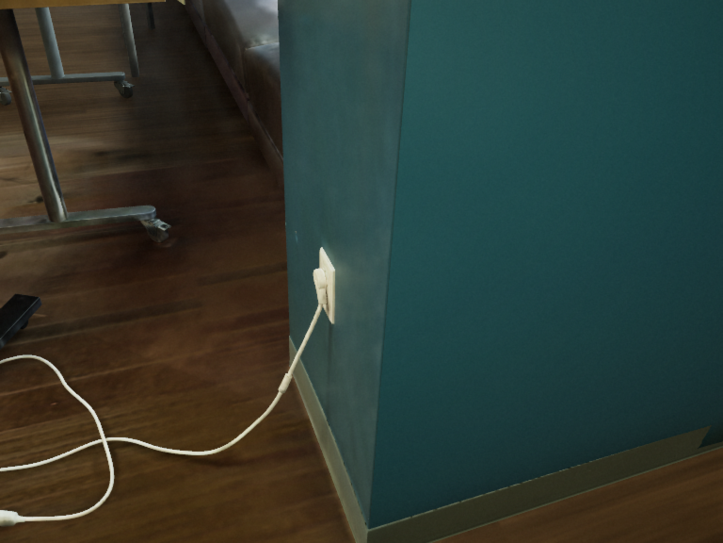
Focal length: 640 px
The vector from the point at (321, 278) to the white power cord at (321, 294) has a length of three centimetres.
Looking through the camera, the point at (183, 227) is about two hundred five centimetres away.
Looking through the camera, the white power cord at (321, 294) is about one hundred nine centimetres away.
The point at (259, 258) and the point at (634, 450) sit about one hundred fourteen centimetres from each other.
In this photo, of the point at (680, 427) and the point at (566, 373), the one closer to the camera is the point at (566, 373).
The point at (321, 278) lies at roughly one hundred eight centimetres from the camera.
